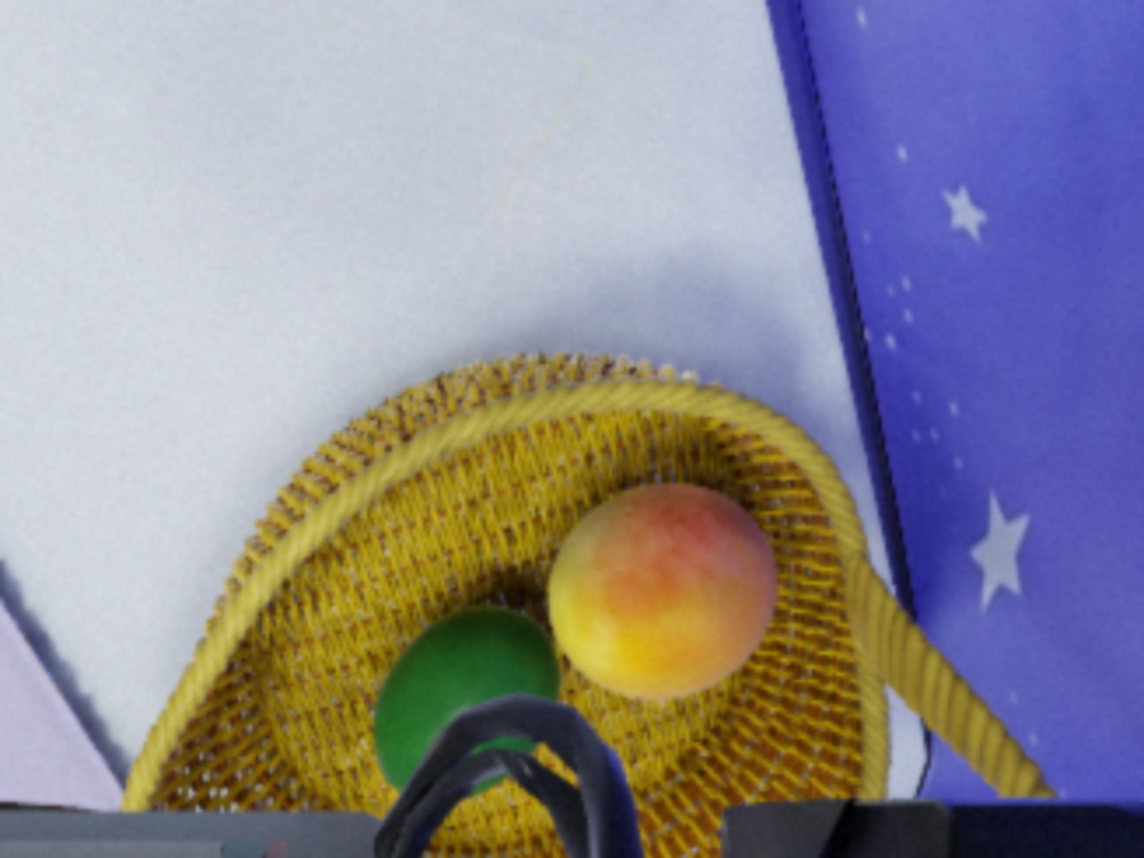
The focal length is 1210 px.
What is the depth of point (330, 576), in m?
0.425
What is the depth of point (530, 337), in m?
0.413
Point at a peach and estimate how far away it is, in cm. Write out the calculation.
Position in the image: (624, 625)
Opposite edges: (549, 591), (776, 591)
Size in the image = 776 - 549 = 227 px
Physical size: about 7.2 cm
Distance from the camera = focal length * physical size / size in the image = 1210 * 7.2 / 227 = 38.4 cm
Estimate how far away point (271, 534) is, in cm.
35.8
